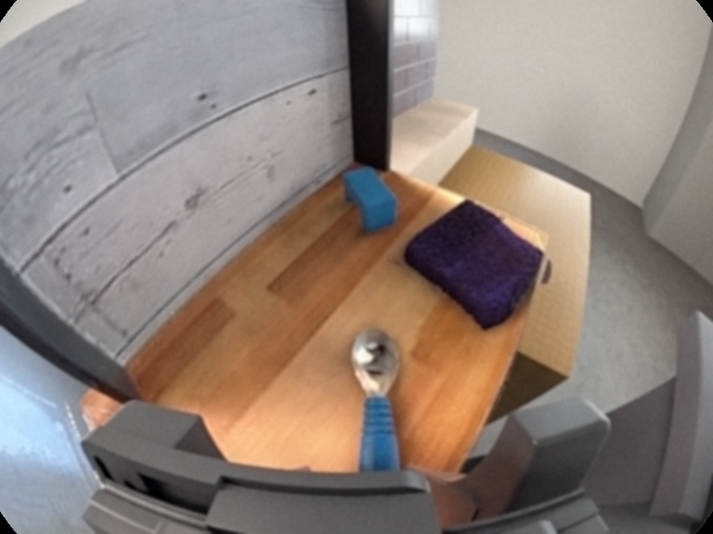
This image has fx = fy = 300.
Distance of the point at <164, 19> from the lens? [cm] 10.6
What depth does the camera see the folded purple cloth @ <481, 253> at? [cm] 23.9
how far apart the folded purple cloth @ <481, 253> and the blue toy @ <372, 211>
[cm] 10.1
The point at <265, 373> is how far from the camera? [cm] 19.1
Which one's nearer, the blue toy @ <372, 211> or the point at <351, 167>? blue toy @ <372, 211>
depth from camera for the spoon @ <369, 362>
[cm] 19.2
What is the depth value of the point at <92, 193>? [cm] 12.5
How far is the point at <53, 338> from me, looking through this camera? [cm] 10.2
